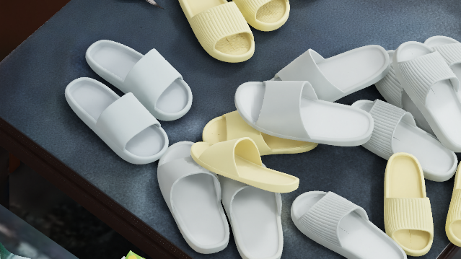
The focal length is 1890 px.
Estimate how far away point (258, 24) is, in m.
4.005
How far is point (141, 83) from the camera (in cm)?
382.5
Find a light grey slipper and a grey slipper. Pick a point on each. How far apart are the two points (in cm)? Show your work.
Light grey slipper: pixel (148, 76), depth ≈ 382.8 cm
Grey slipper: pixel (186, 203), depth ≈ 373.3 cm
Difference in the image plane ≈ 26.6 cm
Depth difference = 382.8 - 373.3 = 9.5 cm
Straight-line distance = √(difference in the image plane² + depth difference²) = √(26.6² + 9.5²) = 28.2 cm
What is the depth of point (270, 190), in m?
3.663
